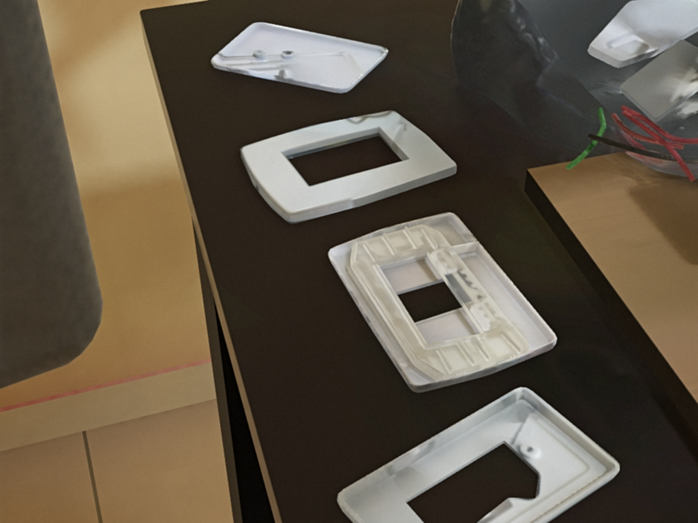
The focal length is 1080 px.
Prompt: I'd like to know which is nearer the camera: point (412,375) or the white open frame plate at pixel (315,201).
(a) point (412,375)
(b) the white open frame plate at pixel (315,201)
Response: (a) point (412,375)

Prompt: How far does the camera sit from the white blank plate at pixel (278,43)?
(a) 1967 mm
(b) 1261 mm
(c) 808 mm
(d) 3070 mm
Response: (c) 808 mm

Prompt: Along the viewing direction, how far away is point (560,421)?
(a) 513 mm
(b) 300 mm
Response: (a) 513 mm

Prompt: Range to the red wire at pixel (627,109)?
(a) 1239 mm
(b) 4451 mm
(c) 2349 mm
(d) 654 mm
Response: (d) 654 mm

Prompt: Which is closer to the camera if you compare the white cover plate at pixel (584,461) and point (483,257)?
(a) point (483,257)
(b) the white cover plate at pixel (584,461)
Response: (b) the white cover plate at pixel (584,461)

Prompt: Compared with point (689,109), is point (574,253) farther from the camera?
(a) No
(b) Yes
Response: (a) No

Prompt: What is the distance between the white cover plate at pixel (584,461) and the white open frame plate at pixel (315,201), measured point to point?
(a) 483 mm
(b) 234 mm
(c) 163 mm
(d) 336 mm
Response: (b) 234 mm

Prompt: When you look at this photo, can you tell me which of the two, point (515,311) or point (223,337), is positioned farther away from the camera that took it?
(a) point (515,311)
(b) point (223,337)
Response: (b) point (223,337)

